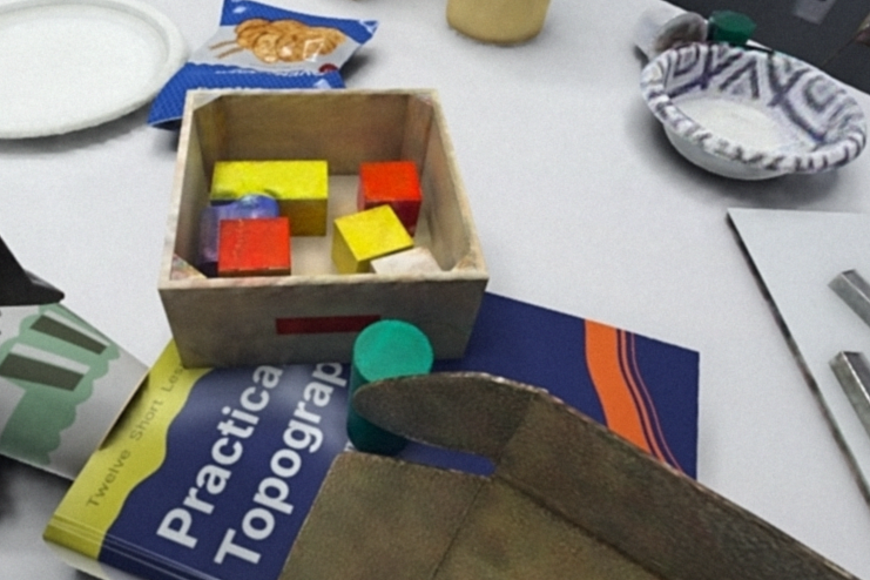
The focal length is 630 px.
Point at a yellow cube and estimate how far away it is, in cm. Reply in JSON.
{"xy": [383, 224], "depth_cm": 30.2}
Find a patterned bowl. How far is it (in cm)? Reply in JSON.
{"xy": [706, 96], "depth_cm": 50.7}
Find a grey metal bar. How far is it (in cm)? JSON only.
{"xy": [867, 402], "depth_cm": 32.2}
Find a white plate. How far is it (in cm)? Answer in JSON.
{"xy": [92, 63], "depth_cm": 51.2}
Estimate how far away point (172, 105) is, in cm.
43.7
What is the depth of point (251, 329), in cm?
26.6
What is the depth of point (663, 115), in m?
0.44
